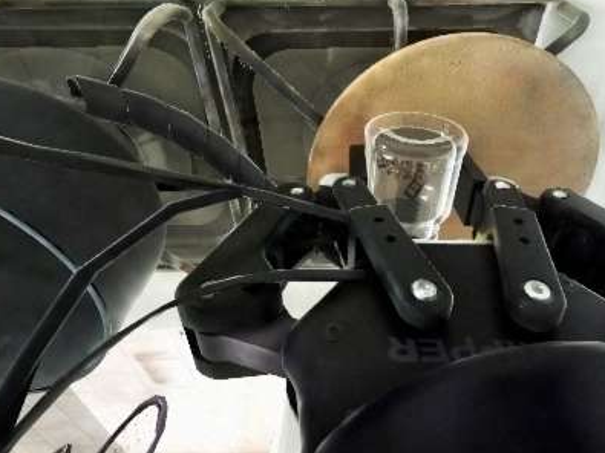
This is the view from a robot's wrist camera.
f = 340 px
On the wrist cam picture, the burner grate at pixel (x=400, y=39) is away from where the fingers aim, vertically, by 5.3 cm up.
Depth-wise, along the approach, the burner grate at pixel (x=400, y=39) lies in front of the fingers by 3.6 cm.
